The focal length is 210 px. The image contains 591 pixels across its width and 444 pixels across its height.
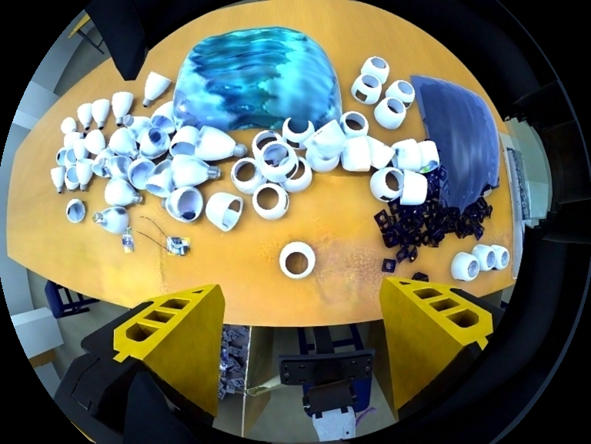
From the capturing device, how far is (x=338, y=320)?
1.251 feet

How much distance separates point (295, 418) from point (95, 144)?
6.325 ft

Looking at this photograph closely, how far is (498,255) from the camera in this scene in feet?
1.092

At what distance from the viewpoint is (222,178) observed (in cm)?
40.0

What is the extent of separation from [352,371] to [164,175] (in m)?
0.570

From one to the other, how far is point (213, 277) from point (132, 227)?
257 millimetres

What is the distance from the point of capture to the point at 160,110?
1.117 feet

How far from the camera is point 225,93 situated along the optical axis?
1.009 feet

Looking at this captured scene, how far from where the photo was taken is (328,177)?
1.289ft

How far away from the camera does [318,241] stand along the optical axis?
389 millimetres

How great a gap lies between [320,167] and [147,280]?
472 millimetres

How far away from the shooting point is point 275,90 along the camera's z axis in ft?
0.993

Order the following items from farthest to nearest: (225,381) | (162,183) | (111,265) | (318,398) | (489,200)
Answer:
(225,381) > (111,265) > (489,200) > (162,183) > (318,398)

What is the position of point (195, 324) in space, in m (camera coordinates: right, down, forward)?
(-0.037, 0.038, 0.064)

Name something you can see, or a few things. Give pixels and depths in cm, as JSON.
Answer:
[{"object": "hollow housing", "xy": [226, 220], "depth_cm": 38.9}]

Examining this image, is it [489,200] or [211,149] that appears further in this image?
[489,200]

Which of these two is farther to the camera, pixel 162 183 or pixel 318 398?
pixel 162 183

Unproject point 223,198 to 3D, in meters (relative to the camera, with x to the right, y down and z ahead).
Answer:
(-0.124, -0.040, 0.341)
